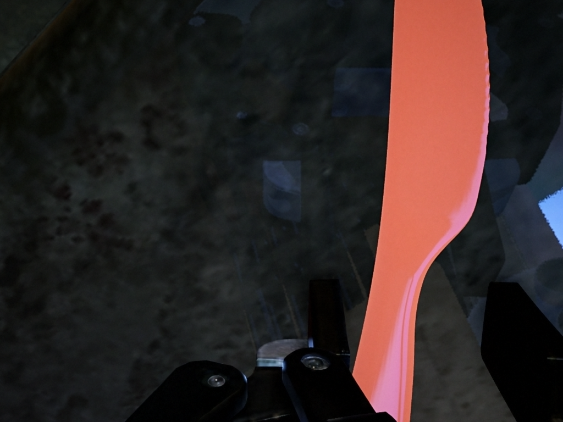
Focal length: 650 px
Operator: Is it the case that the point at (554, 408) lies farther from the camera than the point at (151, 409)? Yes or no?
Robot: yes
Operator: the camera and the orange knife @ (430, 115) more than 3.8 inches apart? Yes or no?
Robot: yes
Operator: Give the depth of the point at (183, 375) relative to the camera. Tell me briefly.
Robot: It's about 4.5 inches away.
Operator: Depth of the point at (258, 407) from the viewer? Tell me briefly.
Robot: It's about 4.6 inches away.
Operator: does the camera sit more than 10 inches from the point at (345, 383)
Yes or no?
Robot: no
